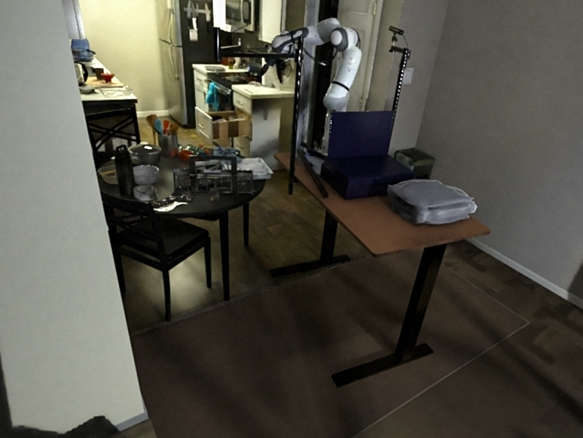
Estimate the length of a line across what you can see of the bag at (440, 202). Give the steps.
Actual span ≈ 42.6 cm
Edges: (389, 199), (475, 205)
Span in pixels = √((475 - 389)² + (205 - 199)²) = 86 px
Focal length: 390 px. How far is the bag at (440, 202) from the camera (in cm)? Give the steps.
Depth = focal length × actual span / span in pixels = 390 × 42.6 / 86 = 193.2 cm
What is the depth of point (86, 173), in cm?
119.5
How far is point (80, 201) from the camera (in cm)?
122.2
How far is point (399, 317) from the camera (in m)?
2.62
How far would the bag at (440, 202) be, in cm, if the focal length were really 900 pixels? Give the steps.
Depth = focal length × actual span / span in pixels = 900 × 42.6 / 86 = 445.8 cm
